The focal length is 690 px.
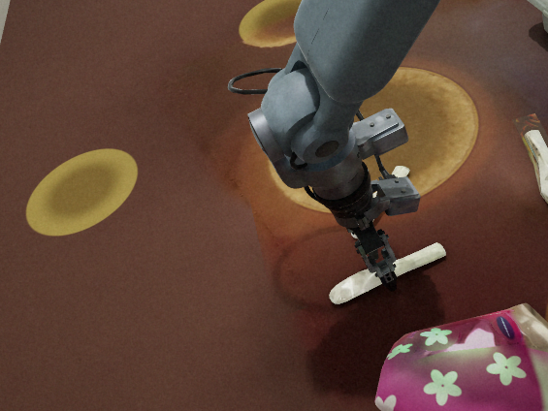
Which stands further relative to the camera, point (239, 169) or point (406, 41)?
point (239, 169)

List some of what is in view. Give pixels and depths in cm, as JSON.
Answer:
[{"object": "wrapped cutlery pack", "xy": [544, 158], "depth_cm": 97.9}, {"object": "large pink tissue pack", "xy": [457, 398], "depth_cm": 70.5}, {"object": "white cutlery packet", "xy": [355, 285], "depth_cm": 92.1}]

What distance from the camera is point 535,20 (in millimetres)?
1231

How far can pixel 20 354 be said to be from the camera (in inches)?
41.05

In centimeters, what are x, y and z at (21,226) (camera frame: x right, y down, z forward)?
(-45.5, 3.8, 125.8)

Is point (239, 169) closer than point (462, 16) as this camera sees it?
Yes

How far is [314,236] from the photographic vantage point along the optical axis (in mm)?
1031

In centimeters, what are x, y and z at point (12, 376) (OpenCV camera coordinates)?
(-38.3, 25.1, 101.7)

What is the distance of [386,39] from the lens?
1.920 ft

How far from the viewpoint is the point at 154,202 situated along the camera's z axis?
119.5 cm

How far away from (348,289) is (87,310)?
415 millimetres

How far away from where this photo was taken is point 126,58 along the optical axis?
157.1 cm

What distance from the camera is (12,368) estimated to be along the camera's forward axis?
1.03 meters

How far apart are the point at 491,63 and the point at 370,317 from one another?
0.55 metres

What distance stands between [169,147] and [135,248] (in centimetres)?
24.3

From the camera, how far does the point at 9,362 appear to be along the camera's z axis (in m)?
1.04

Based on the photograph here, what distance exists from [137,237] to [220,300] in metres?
0.23

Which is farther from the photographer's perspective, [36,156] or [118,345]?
[36,156]
